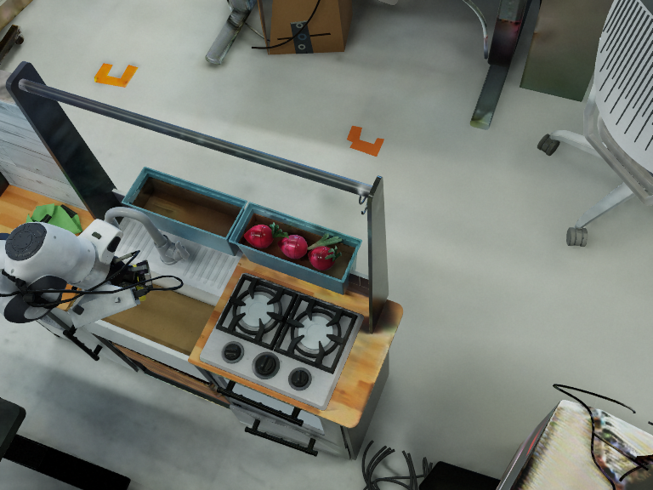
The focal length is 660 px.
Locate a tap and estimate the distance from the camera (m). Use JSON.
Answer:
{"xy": [131, 213], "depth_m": 1.367}

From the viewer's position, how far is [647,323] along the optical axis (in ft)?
6.434

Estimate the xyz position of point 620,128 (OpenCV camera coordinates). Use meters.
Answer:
(0.749, -0.296, 1.675)

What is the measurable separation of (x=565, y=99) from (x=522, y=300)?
81.6 cm

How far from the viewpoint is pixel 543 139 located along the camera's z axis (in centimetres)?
222.5

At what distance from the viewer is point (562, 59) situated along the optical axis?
7.281 feet

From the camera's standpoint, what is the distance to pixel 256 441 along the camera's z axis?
74.78 inches

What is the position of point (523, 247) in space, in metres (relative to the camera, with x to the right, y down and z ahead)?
(0.632, 0.010, 2.109)

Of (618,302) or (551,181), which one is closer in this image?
(618,302)

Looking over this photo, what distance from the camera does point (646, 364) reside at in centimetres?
190.6

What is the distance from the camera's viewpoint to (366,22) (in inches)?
103.17

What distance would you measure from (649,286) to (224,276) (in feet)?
4.343

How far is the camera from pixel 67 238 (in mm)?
1118

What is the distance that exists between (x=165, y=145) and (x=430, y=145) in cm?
96.8

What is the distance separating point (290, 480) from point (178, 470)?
1.060ft

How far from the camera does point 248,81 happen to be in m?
2.531

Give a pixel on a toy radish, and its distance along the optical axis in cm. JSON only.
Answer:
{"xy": [258, 237], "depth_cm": 137.0}

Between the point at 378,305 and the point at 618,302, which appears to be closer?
the point at 378,305

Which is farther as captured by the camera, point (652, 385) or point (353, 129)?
point (353, 129)

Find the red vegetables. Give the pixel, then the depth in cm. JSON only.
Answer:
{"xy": [325, 254], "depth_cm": 133.6}

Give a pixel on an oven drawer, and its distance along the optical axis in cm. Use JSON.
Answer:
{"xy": [276, 429], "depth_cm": 178.8}
